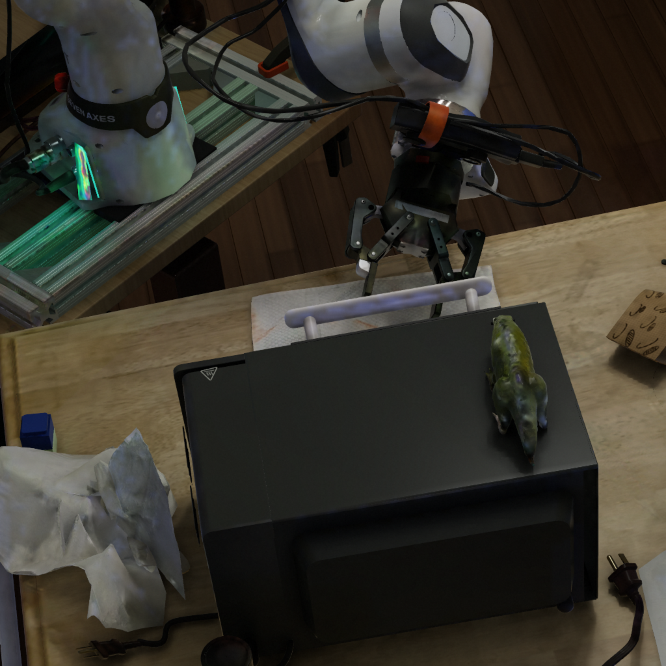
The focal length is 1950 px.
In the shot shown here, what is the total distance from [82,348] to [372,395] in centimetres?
49.5

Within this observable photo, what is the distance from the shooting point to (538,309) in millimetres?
1839

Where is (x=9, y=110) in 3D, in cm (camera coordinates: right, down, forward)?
(-41.1, -28.3, 247.4)

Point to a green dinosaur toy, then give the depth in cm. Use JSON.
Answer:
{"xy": [512, 384], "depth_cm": 170.0}

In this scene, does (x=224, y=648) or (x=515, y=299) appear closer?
(x=224, y=648)

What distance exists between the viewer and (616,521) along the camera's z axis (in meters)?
1.913

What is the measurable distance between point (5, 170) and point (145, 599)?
0.673 m

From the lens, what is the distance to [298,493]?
67.04 inches

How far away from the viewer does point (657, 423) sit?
78.78 inches

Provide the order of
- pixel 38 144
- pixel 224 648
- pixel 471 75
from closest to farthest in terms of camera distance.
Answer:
pixel 224 648
pixel 471 75
pixel 38 144

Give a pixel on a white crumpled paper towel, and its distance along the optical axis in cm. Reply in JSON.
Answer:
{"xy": [118, 506], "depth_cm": 190.6}

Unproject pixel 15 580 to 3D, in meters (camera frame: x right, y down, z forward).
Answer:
(-0.505, 0.393, 3.098)

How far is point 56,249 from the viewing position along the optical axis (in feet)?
7.685

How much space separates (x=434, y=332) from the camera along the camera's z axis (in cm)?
183.0

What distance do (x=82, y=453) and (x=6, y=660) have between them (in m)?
0.227

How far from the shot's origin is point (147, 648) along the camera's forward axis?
1.855m

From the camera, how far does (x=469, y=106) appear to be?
2.031m

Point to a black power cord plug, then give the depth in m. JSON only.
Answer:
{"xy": [622, 575], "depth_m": 1.838}

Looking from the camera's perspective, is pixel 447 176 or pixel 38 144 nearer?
pixel 447 176

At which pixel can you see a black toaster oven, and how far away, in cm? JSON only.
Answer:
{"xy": [283, 448], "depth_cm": 174.3}

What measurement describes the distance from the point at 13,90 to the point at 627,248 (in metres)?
0.832
